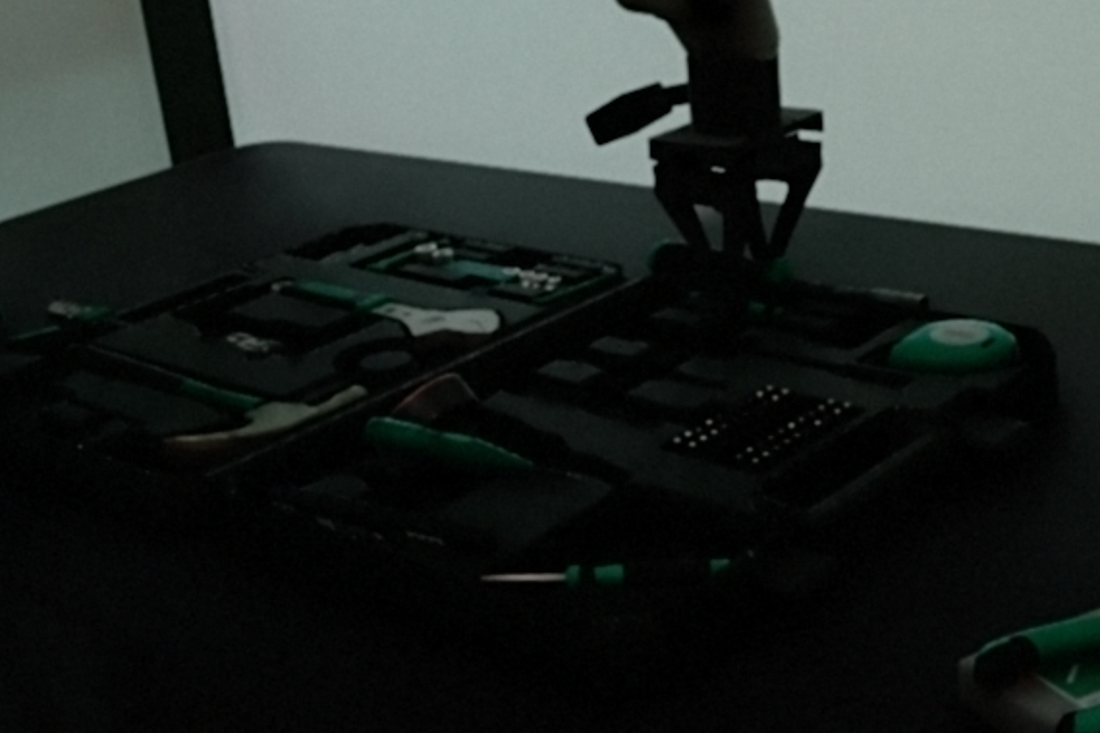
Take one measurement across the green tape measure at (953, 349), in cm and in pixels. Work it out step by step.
True size ≈ 6.3 cm
Opposite edges: (891, 349), (1018, 349)
Size in pixels = 1018 - 891 = 127 px
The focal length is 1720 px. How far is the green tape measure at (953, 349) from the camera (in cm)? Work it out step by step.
Distance from the camera = focal length · true size / size in pixels = 1720 · 6.3 / 127 = 85.3 cm
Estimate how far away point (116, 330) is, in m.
1.064
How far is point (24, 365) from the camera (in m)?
1.021
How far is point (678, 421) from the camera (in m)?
0.858
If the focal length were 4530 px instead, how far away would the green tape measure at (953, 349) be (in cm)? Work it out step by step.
Distance from the camera = focal length · true size / size in pixels = 4530 · 6.3 / 127 = 224.7 cm
